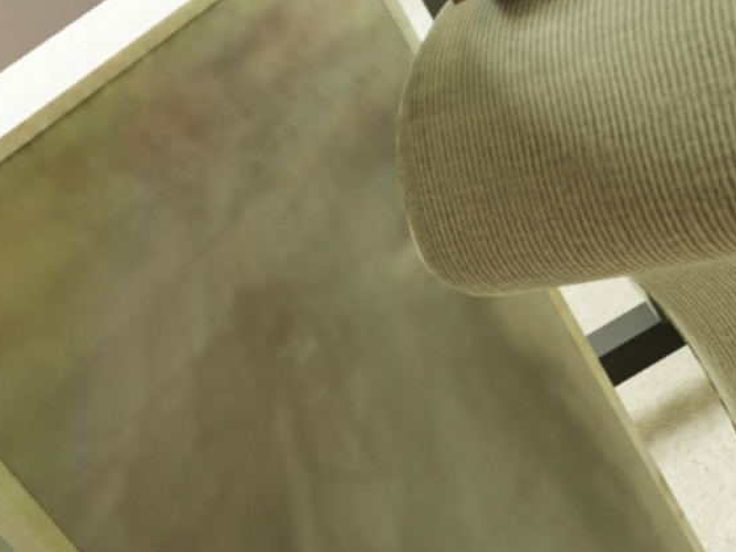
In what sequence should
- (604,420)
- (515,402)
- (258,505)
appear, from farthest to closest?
(604,420) → (515,402) → (258,505)

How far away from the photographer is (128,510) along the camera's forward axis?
2.236 feet

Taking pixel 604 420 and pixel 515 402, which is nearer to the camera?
pixel 515 402

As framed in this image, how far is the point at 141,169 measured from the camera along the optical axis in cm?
70.4

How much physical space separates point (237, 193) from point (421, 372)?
0.173 m

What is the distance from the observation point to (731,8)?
21.48 inches

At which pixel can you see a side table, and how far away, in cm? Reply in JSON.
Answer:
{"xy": [278, 436], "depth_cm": 74.7}

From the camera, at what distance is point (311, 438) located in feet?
2.501

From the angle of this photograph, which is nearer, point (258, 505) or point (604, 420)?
point (258, 505)

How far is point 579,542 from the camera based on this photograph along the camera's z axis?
2.990 ft

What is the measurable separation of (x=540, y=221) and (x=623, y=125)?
0.260 feet

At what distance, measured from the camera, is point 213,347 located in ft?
2.376

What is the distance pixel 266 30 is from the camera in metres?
0.766

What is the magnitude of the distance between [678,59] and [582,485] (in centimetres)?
43.0

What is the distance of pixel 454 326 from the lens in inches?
33.33

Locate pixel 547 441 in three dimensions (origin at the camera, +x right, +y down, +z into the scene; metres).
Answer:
(0.127, 0.117, 0.897)

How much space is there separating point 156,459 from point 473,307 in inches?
10.13

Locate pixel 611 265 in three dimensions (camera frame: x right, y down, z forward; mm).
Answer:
(125, -5, 648)
